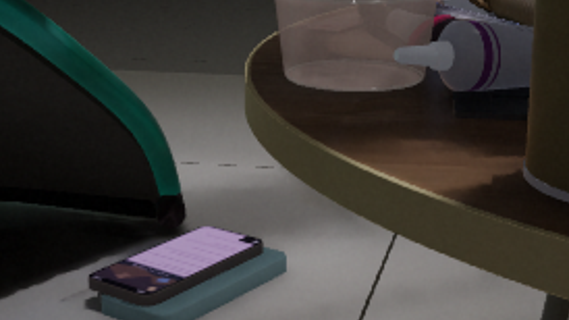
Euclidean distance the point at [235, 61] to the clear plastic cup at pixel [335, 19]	60.0 inches
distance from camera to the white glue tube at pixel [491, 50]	15.4 inches
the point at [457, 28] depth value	15.6 inches
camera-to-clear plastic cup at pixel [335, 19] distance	16.1 inches
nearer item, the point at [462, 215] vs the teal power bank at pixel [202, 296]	The point at [462, 215]
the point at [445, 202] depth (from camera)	11.7 inches
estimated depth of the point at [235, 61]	75.7 inches
